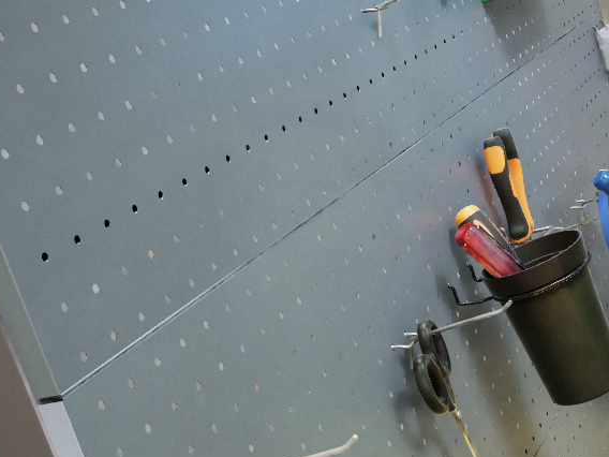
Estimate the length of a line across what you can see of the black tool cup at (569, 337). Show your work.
True span ~ 9.7 cm
Opposite edges: (546, 289), (598, 397)
Apparent span = sqrt((598 - 546)**2 + (397 - 289)**2) = 120 px
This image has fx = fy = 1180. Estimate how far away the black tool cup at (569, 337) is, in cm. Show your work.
Depth = focal length * true span / apparent span = 1180 * 9.7 / 120 = 95.4 cm
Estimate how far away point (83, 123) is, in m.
0.582
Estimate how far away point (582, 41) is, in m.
1.453
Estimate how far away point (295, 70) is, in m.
0.785
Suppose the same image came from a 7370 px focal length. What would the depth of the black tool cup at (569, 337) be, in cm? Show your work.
Depth = focal length * true span / apparent span = 7370 * 9.7 / 120 = 595.7 cm
